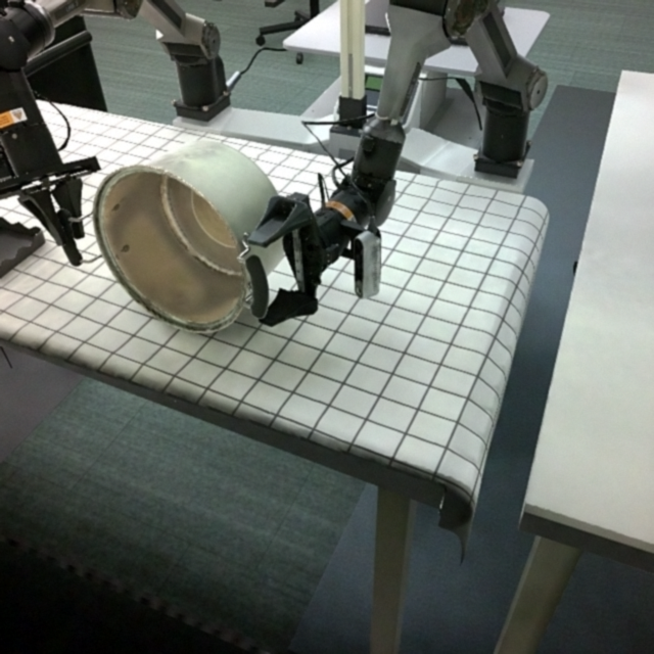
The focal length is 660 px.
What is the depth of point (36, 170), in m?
0.785
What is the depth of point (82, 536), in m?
1.481
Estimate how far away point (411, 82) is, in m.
0.815
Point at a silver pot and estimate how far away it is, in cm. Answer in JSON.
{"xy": [193, 226], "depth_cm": 93.2}
